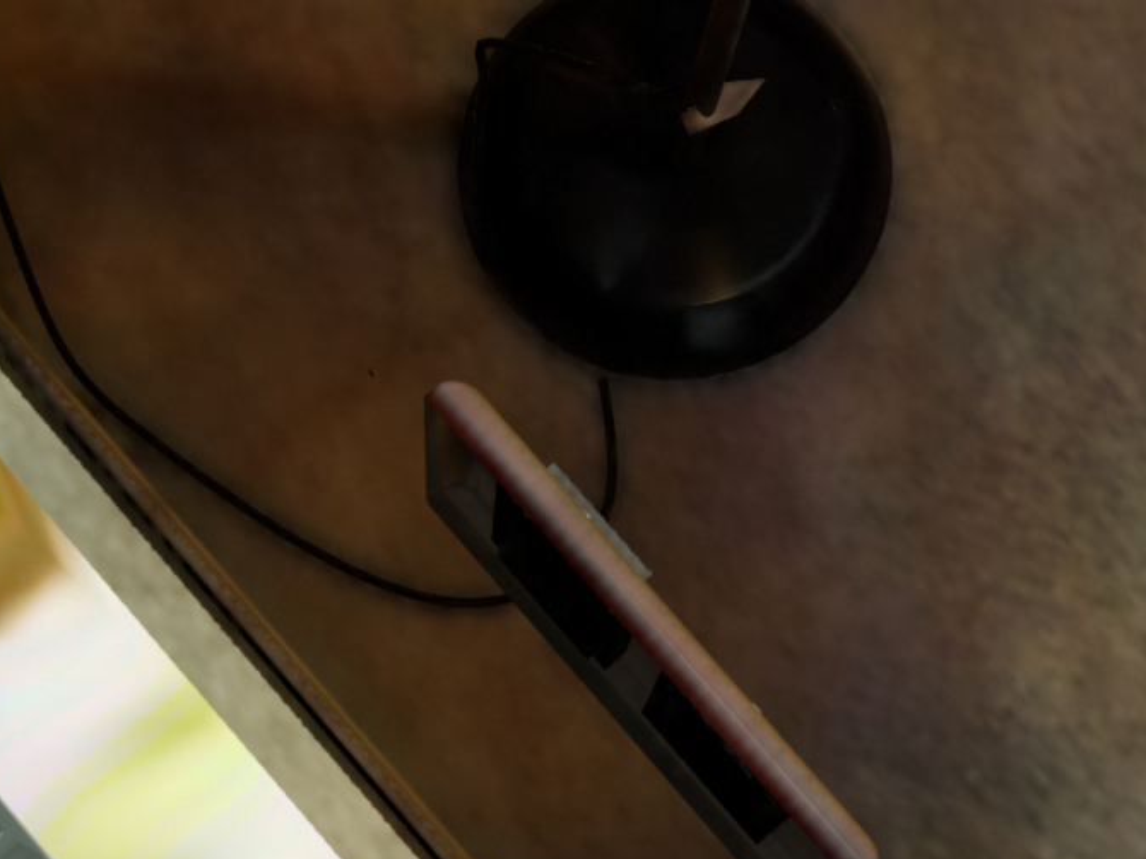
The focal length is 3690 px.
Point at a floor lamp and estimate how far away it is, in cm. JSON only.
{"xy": [741, 201], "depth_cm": 190.9}
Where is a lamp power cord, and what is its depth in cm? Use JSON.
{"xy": [141, 433], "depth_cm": 192.4}
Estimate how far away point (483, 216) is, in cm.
193.1
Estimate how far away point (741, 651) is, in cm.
191.5
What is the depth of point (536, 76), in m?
1.925
